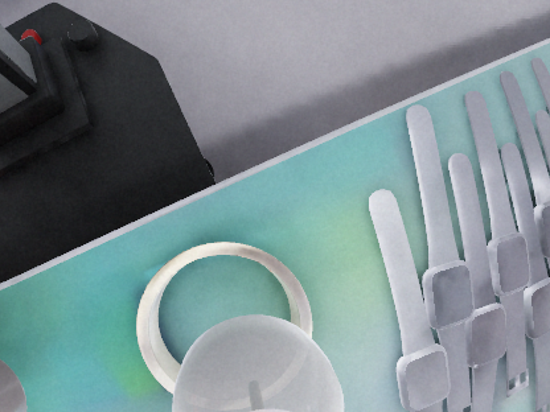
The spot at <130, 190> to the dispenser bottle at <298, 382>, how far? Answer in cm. about 62.0 cm
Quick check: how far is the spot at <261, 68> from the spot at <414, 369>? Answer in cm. about 94.0 cm
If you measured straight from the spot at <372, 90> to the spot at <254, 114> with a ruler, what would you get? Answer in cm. about 35.1 cm
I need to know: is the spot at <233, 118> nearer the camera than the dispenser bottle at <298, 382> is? no
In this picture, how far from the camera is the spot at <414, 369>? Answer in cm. about 23.7 cm
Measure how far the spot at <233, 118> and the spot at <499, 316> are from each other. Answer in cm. about 86.3 cm
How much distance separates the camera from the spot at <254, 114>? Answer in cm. about 101.3 cm
